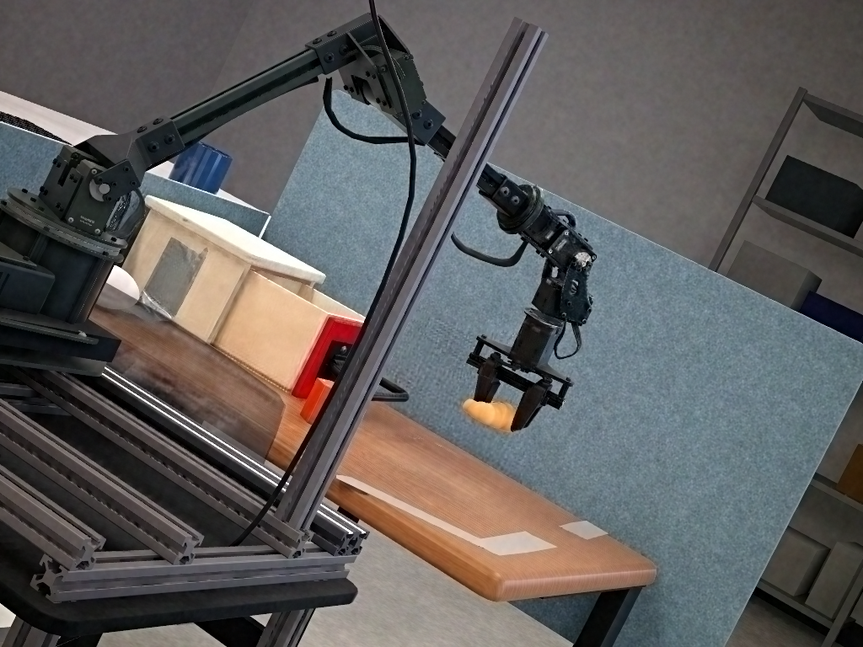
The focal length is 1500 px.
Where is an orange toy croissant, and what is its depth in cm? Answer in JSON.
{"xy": [495, 415], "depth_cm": 139.3}
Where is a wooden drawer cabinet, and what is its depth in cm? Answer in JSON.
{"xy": [207, 301], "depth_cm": 151.7}
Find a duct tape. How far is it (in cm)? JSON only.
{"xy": [158, 291], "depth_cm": 154.5}
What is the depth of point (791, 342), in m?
1.496
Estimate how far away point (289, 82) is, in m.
1.200
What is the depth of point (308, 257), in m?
1.755
